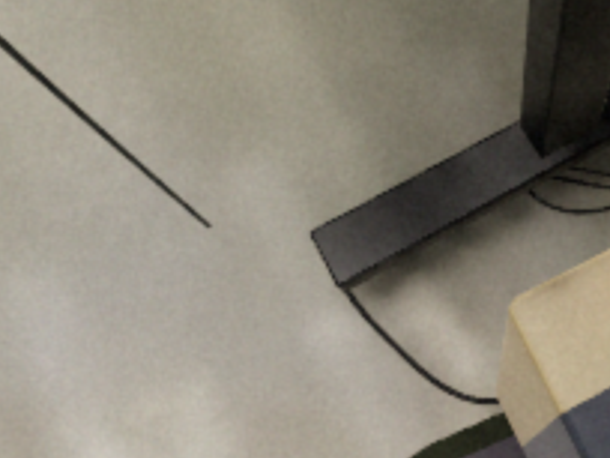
In this image, the depth of the spot at pixel (151,127) is roughly 1.00 m.
From the lens, the spot at pixel (285,139) is about 0.96 m away.
The spot at pixel (330,205) lies at a distance from the spot at pixel (151,127) of about 0.25 m.
The spot at pixel (249,264) lies at roughly 0.92 m from the camera.
The distance from the camera to the spot at pixel (330,205) is 0.92 m.
The depth of the spot at pixel (482,52) is 0.93 m.
The spot at pixel (204,270) appears at a camera distance of 0.93 m.
The scene depth at the spot at pixel (85,420) is 0.91 m.
